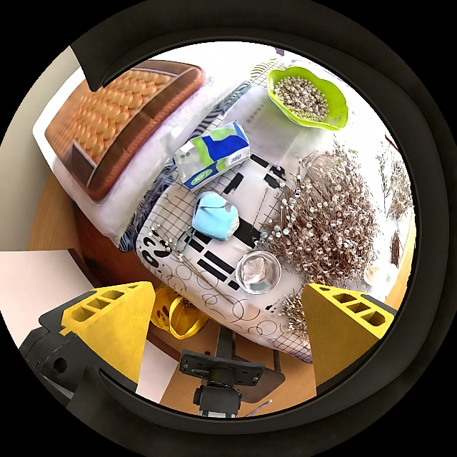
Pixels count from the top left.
The spot at 217,143 lies roughly 10.1 in from the fingertips.
The side of the gripper that the light blue pouch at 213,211 is on is the left.
Relative to the gripper, the spot at 310,206 is on the right.
I need to move sideways to line up with the spot at 342,225, and the move is 8.3 in right.
The fingertips would draw level with the light blue pouch after a forward move of 9.2 in.
From the lens, the spot at 342,225 is about 10.3 in away.
